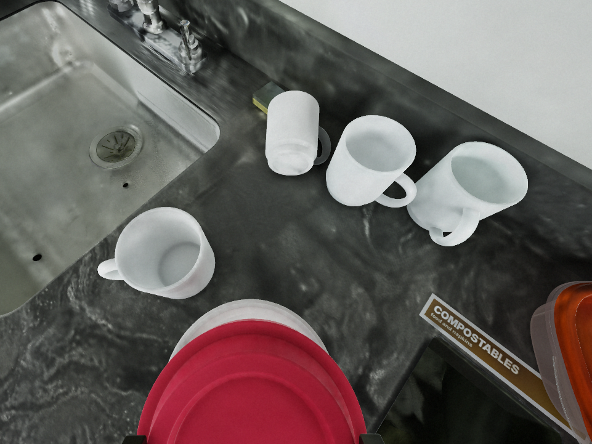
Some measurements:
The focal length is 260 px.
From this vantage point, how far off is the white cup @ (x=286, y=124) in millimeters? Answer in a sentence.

From where the picture was taken, the white cup @ (x=286, y=124) is about 314 millimetres away.

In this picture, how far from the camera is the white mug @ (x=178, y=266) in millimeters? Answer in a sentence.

The picture puts the white mug @ (x=178, y=266) at a depth of 287 millimetres.

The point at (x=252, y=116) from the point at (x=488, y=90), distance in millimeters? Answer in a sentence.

From the point at (x=252, y=116) to the point at (x=488, y=90) it is 284 millimetres.

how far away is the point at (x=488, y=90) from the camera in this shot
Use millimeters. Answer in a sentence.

The depth of the point at (x=488, y=90) is 303 millimetres.

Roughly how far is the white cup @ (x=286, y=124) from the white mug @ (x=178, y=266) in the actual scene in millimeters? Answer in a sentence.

The segment joining the white cup @ (x=286, y=124) and the white mug @ (x=178, y=266) has a length of 216 millimetres.

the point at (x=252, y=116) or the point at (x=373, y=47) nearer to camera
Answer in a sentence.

Of the point at (x=373, y=47) and the point at (x=252, y=116), the one nearer the lens is the point at (x=373, y=47).

